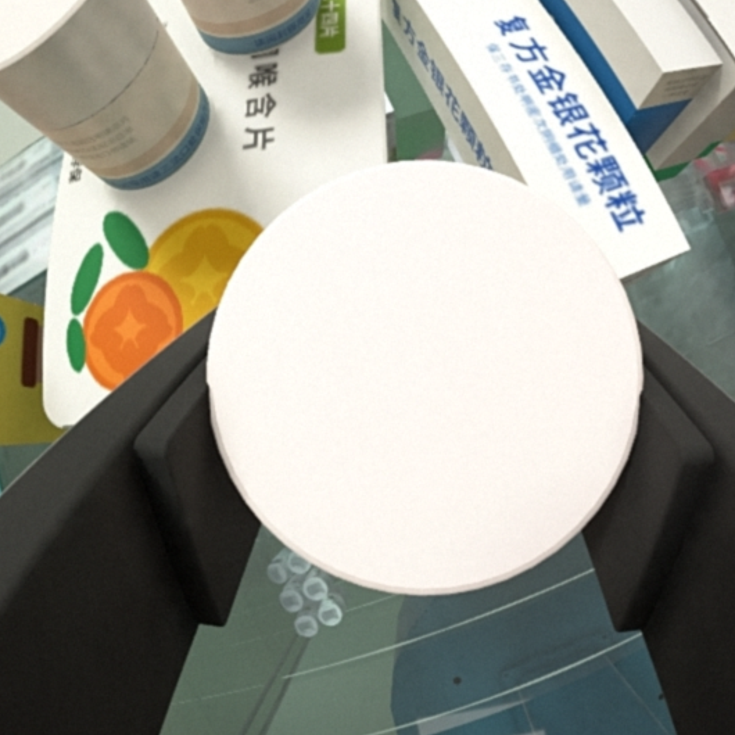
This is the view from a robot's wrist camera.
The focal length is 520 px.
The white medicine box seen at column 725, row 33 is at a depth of 0.09 metres.
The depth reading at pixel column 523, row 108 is 0.13 metres.
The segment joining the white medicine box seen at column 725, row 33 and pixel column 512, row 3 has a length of 0.07 metres.
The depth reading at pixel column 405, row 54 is 0.18 metres.
